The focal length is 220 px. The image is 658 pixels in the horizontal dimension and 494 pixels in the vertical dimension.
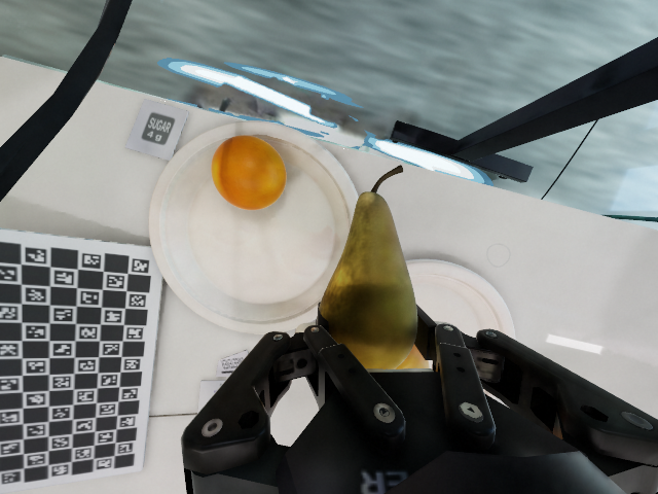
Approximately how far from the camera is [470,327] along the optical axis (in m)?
0.268

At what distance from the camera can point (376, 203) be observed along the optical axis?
13.4 centimetres

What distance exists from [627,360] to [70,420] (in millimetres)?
671

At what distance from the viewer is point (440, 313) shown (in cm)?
26.4

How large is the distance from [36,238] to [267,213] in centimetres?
20.7

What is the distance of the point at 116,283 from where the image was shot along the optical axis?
0.233 metres

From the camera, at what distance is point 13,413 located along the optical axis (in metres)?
0.232

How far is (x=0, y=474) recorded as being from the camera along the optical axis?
242 millimetres

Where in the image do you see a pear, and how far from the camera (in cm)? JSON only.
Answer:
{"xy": [370, 313], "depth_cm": 12.0}

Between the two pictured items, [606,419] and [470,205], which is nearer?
[606,419]

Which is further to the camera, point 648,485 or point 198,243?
point 198,243

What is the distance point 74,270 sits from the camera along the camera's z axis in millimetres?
219

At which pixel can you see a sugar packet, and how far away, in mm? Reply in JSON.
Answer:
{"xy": [162, 124], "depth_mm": 226}

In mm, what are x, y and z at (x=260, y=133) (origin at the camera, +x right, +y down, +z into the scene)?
(-65, -109, 214)

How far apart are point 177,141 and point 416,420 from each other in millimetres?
291

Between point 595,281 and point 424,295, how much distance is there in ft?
0.682

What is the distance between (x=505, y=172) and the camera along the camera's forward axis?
0.958m

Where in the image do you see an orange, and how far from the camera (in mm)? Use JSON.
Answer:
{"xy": [256, 176], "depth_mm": 188}

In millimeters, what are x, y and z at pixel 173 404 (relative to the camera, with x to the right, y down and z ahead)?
(-195, 198, 281)

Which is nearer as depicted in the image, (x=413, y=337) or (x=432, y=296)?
(x=413, y=337)
